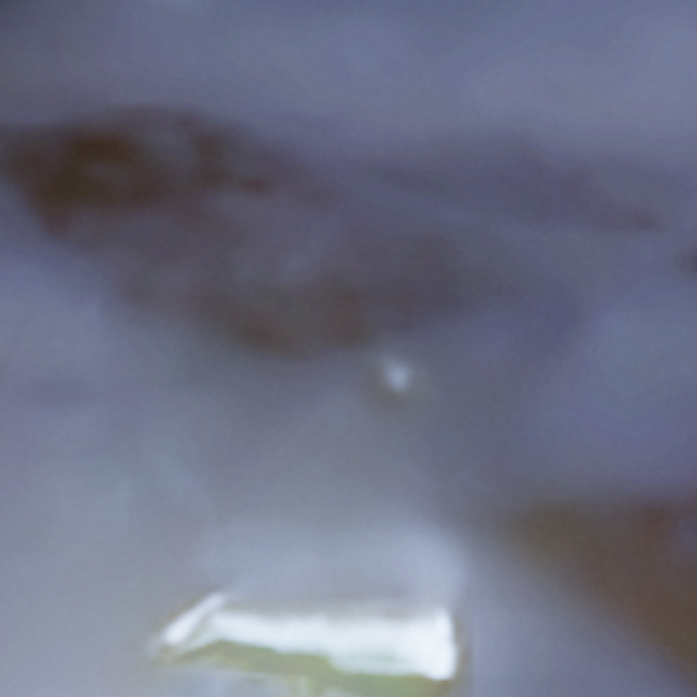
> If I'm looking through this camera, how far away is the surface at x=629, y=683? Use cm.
19.7 cm from the camera.
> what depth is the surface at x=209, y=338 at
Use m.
Approximately 0.229 m.
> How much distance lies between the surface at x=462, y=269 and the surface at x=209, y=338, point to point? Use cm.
Approximately 6.2 cm.
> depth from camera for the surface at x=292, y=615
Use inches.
It's about 7.9 in away.
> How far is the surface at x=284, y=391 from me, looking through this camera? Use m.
The surface at x=284, y=391 sits about 0.223 m away.
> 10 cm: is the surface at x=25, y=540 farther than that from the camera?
yep
